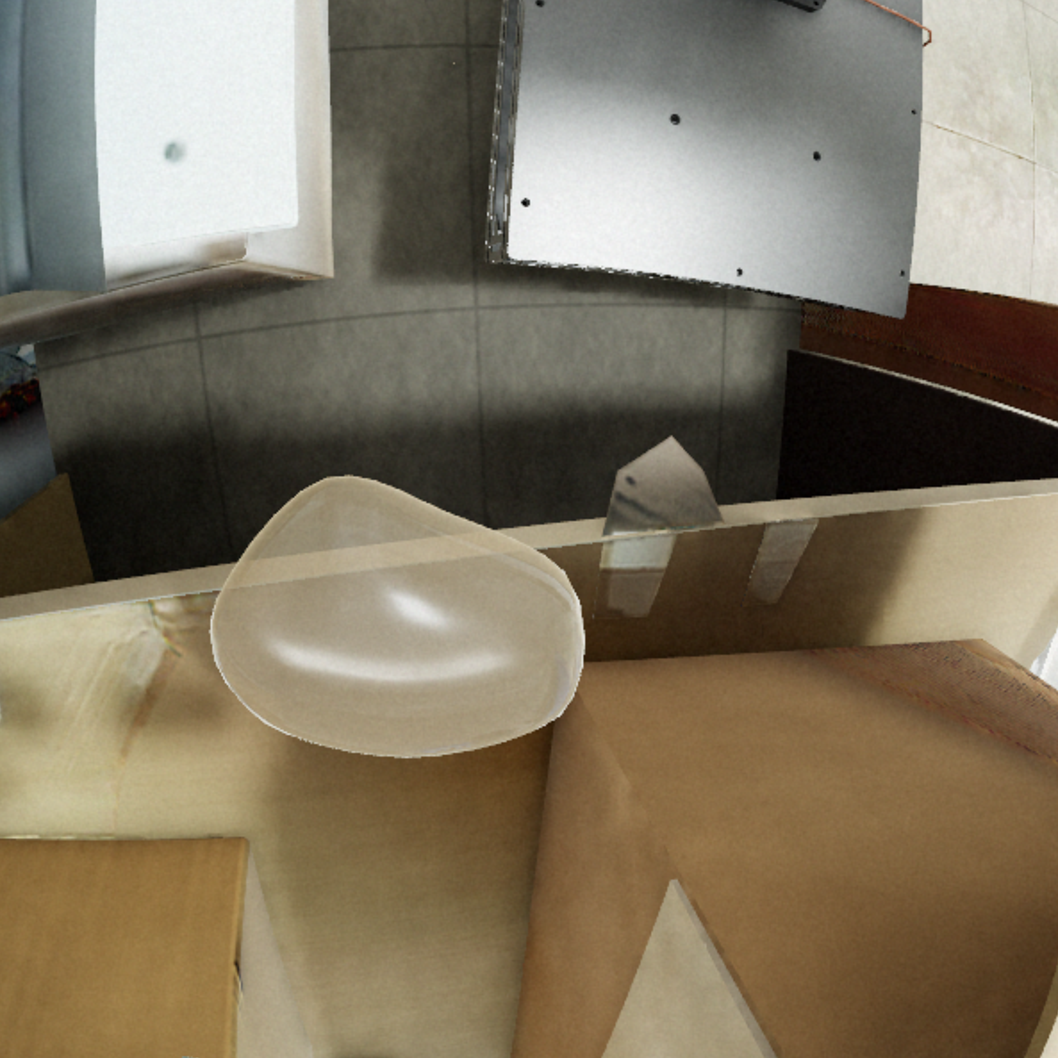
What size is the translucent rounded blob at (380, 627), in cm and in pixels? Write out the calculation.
Actual size ≈ 12.4 cm
Edge pixels: (235, 565), (565, 707)
Size in the image = √((565 - 235)² + (707 - 565)²) = 359 px
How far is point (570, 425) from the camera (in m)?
1.108
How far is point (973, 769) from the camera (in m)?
0.231
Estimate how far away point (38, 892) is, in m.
0.239
